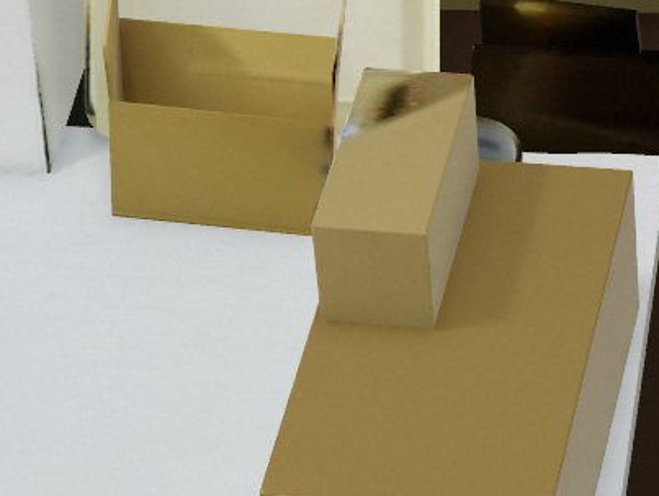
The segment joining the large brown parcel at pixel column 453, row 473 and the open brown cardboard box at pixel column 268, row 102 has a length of 0.48m.
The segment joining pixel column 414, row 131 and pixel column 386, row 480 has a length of 0.25m.
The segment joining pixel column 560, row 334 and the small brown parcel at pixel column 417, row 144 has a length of 0.15m.
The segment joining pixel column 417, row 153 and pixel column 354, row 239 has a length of 0.08m.
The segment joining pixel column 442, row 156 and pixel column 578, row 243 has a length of 0.11m.
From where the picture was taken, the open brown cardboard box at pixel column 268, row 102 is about 3.09m away.
